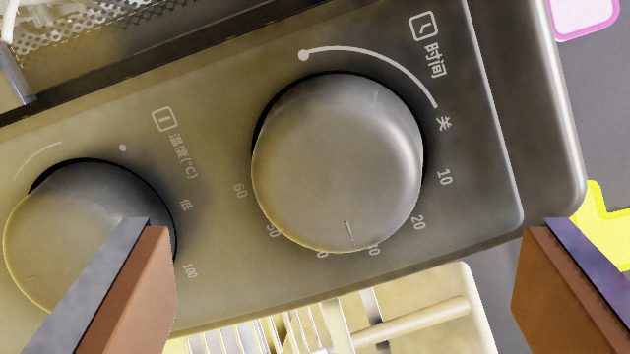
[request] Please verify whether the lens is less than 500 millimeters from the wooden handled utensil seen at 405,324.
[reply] yes
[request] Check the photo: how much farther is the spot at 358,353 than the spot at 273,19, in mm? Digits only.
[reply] 255
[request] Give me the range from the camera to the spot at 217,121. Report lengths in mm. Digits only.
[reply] 126
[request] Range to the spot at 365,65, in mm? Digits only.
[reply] 117
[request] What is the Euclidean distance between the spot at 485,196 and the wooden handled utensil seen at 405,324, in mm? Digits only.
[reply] 233
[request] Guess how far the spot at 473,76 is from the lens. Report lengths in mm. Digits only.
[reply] 116
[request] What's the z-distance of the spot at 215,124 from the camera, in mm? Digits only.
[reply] 126
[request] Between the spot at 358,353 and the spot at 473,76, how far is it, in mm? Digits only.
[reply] 299
